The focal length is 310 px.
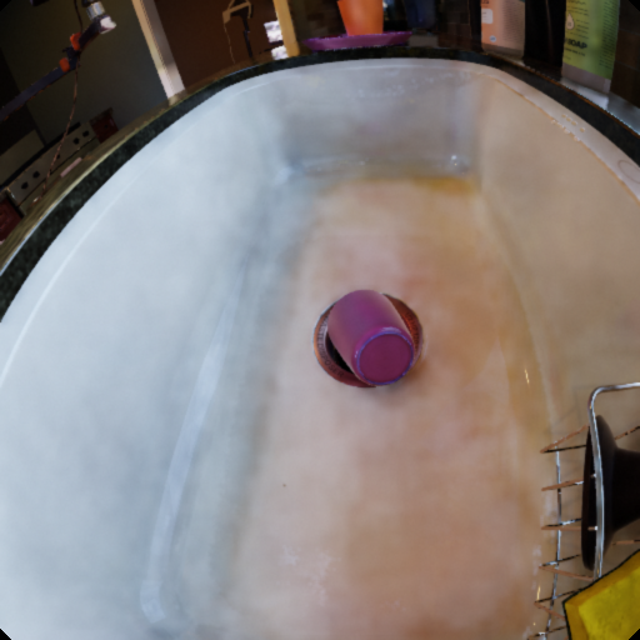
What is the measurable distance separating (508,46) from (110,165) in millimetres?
515

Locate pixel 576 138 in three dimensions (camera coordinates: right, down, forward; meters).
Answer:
(0.207, -0.147, 0.153)

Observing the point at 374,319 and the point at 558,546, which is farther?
the point at 374,319

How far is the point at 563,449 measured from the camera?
0.131 meters

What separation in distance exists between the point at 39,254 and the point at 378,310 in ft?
0.902

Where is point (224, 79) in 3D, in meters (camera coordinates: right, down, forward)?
(-0.144, -0.363, 0.346)

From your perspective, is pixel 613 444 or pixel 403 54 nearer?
pixel 613 444

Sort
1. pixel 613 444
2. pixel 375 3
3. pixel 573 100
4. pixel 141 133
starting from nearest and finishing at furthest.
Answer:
pixel 613 444
pixel 573 100
pixel 141 133
pixel 375 3

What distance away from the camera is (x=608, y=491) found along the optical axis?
0.076 meters

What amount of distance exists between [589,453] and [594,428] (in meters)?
0.013

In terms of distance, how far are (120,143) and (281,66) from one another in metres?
0.317

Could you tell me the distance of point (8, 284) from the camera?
12.1 cm

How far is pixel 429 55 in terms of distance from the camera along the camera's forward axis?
0.320 metres

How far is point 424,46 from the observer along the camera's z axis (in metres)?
0.311

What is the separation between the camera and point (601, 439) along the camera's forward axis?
9.1 cm

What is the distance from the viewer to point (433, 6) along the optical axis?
66.0cm

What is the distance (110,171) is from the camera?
199 millimetres
